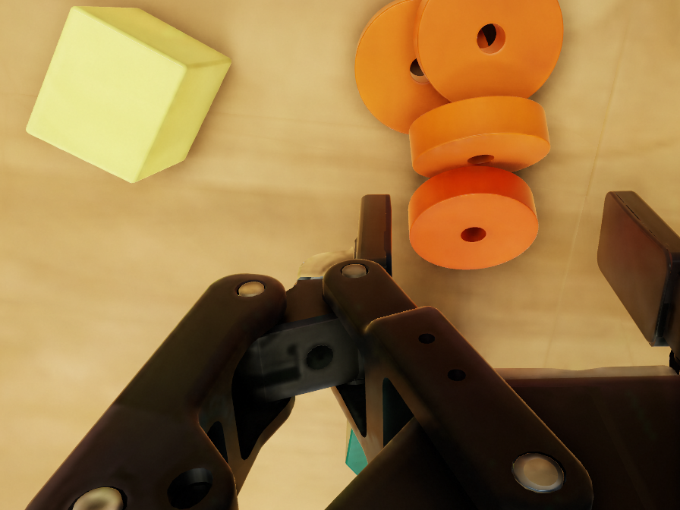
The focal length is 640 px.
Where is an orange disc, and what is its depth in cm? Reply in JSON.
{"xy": [451, 34], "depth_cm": 15.7}
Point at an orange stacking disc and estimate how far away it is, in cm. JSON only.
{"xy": [443, 210], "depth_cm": 17.3}
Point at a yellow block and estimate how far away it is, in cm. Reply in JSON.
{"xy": [105, 105], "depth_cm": 15.3}
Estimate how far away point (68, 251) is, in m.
0.199
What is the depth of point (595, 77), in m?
0.184
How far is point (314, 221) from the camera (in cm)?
19.8
